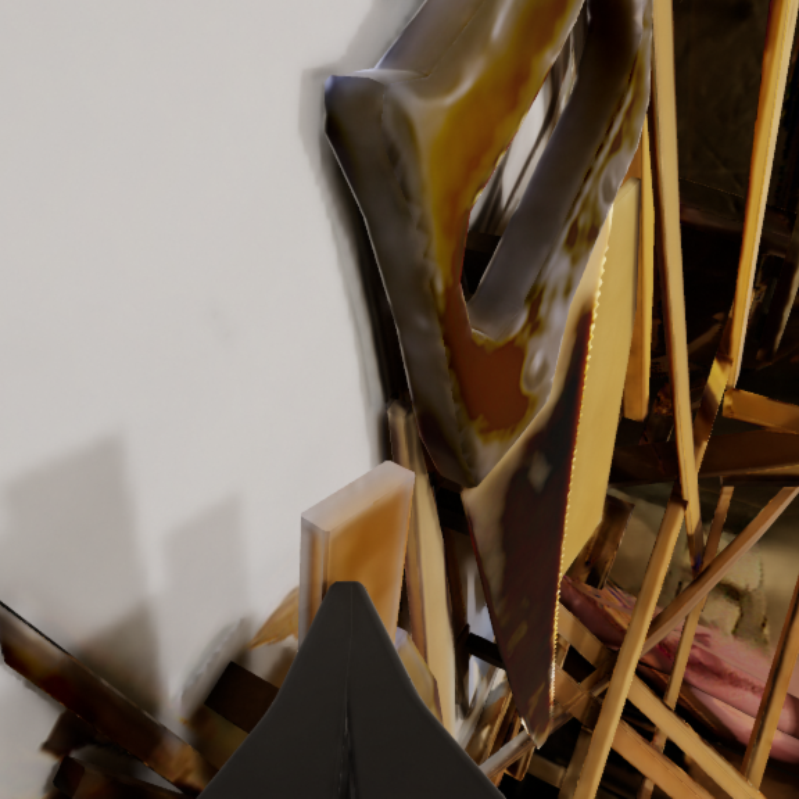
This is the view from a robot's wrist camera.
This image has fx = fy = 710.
In the gripper's frame of reference, is the pointed strip at pixel [60, 672] up or down from the jaws' axis, and how much? (in cm) Positive means down.
=> 2.6
In the gripper's frame of reference, is the wooden slat at pixel [663, 135] up or down from the jaws' axis, and how much? (in cm) Positive means down.
=> -4.2
In the gripper's frame of reference, is the hand saw at pixel [439, 161] up or down from the jaws' axis, and how much? (in cm) Count down as positive.
=> -5.1
In the gripper's frame of reference, is the wooden scraps at pixel [590, 715] up or down from the jaws' axis, and how much? (in cm) Use signs: + is down.
=> 31.2
In the gripper's frame of reference, is the long wood slat at pixel [767, 93] up or down from the jaws' axis, and how much? (in cm) Positive means down.
=> -5.1
In the gripper's frame of reference, is the spot at pixel [72, 766] up or down from the jaws' axis, and how much? (in cm) Positive means down.
=> 5.0
